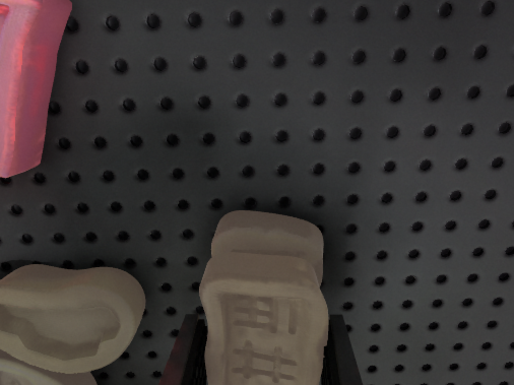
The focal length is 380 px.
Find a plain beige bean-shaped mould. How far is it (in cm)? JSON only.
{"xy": [69, 301], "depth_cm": 14.6}
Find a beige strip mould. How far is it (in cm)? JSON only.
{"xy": [274, 358], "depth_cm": 12.8}
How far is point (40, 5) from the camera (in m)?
0.104
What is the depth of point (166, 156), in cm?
13.6
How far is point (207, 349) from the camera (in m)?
0.120
